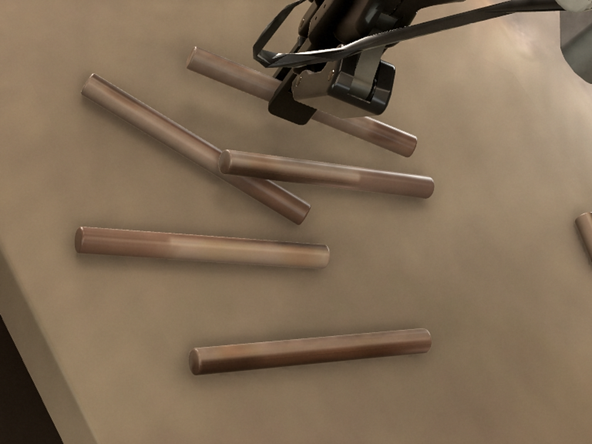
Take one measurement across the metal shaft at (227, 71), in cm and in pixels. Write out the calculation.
Actual size ≈ 4.6 cm
Edges: (188, 56), (275, 91)
Size in pixels = √((275 − 188)² + (91 − 56)²) = 94 px
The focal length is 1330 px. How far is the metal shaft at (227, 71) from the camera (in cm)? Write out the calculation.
Depth = focal length × actual size ÷ size in pixels = 1330 × 4.6 ÷ 94 = 65.1 cm
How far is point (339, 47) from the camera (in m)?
0.570
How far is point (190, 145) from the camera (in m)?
0.644
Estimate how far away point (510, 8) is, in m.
0.542
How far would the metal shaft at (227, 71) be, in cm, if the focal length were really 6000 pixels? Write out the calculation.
Depth = focal length × actual size ÷ size in pixels = 6000 × 4.6 ÷ 94 = 293.6 cm
